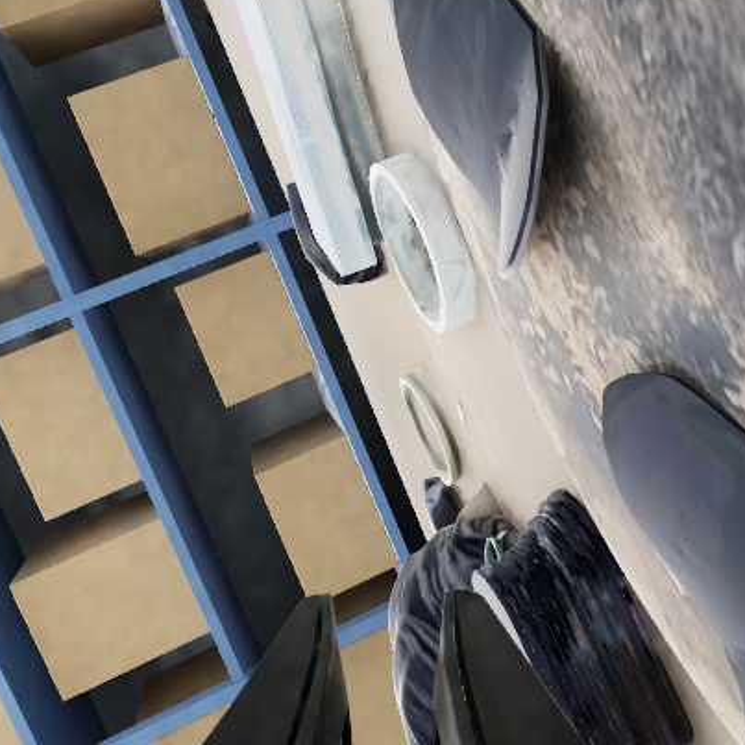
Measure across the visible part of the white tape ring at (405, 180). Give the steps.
Physical span ≈ 8.7 cm
Opposite edges: (390, 157), (457, 325)
Apparent span = √((457 - 390)² + (325 - 157)²) = 181 px
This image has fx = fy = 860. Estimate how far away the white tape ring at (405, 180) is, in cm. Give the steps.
Depth = focal length · physical span / apparent span = 860 · 8.7 / 181 = 41.3 cm
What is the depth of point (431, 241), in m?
0.388
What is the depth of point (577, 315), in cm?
25.8
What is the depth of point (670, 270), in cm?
19.3
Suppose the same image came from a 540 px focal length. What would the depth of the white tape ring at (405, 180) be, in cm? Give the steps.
Depth = focal length · physical span / apparent span = 540 · 8.7 / 181 = 26.0 cm
